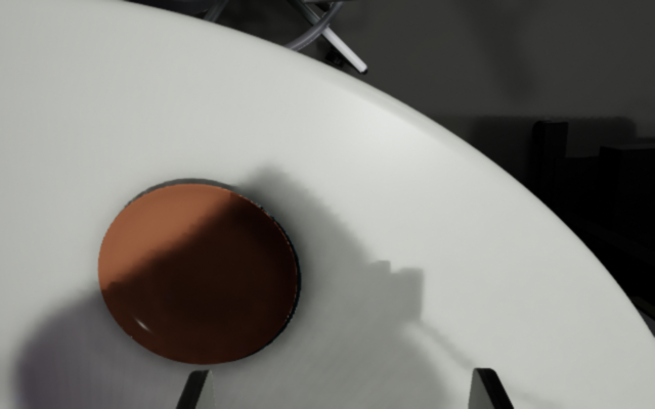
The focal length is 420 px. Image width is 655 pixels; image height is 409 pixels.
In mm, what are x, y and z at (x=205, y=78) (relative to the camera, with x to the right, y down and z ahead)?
(-58, -60, 199)

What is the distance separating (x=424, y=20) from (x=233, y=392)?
118.5 cm

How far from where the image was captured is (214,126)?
204 mm

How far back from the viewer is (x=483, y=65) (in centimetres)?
122.7

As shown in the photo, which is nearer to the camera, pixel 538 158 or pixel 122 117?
pixel 122 117

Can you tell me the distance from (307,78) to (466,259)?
126 mm

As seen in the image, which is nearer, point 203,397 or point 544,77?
point 203,397

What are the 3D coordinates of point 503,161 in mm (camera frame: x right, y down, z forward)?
(545, -135, 1302)

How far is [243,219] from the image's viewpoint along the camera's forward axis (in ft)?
0.686

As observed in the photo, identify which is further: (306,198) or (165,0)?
(165,0)

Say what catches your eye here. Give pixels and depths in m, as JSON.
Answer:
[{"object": "orange plate", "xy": [231, 267], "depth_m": 0.217}]

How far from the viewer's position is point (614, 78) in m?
1.245

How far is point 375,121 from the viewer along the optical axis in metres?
0.206

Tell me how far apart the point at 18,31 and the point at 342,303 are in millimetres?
204

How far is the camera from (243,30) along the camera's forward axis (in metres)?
1.186

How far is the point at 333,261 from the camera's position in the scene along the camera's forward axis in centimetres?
22.4

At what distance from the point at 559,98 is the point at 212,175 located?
52.10 inches

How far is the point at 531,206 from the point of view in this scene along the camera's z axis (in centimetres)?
21.9
